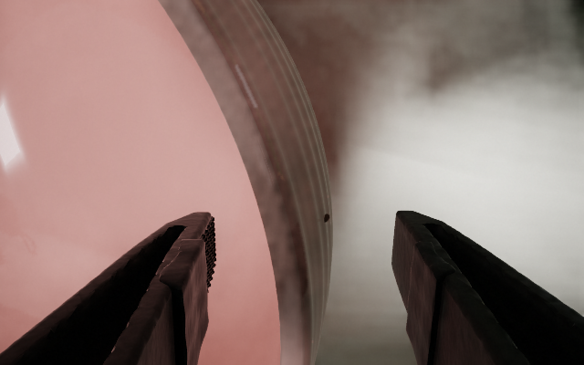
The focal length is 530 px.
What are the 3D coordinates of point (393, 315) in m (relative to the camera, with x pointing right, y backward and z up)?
(0.029, -0.149, -0.037)

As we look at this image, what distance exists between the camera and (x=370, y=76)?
0.13 meters

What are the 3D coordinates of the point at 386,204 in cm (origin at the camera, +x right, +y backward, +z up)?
(2.5, -14.1, -0.6)

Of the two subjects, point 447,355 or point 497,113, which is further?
point 497,113

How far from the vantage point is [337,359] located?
0.16 meters

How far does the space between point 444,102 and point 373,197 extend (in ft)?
0.10

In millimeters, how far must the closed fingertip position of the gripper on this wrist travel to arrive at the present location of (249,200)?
58

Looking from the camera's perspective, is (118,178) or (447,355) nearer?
(447,355)

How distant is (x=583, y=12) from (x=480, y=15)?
0.066 feet

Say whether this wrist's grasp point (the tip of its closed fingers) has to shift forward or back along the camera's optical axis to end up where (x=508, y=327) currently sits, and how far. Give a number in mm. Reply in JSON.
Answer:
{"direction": "back", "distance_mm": 26}

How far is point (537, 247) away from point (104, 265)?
12.5cm

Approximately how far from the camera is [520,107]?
0.397 feet

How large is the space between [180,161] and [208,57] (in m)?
0.09

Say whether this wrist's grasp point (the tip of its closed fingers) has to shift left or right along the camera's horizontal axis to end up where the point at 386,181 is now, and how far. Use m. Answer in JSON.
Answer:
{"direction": "right", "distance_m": 0.023}

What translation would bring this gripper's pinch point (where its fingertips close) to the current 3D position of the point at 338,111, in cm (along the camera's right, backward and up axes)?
(1.0, -5.2, 3.1)

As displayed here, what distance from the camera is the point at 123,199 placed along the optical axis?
0.16 meters

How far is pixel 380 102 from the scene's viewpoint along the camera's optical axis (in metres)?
0.13

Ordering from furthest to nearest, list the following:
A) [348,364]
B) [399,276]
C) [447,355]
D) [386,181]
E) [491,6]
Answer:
1. [348,364]
2. [386,181]
3. [491,6]
4. [399,276]
5. [447,355]

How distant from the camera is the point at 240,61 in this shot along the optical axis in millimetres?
63

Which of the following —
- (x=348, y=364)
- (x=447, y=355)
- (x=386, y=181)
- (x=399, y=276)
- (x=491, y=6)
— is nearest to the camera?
(x=447, y=355)

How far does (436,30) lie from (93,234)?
0.12 meters

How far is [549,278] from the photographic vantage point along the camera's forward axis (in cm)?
13.0

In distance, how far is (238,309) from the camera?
144mm

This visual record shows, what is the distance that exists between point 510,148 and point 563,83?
18 mm

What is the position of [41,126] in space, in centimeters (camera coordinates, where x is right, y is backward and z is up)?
(-7.6, -16.1, 1.7)

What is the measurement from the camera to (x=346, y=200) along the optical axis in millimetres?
145

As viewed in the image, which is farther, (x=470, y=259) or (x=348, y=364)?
(x=348, y=364)
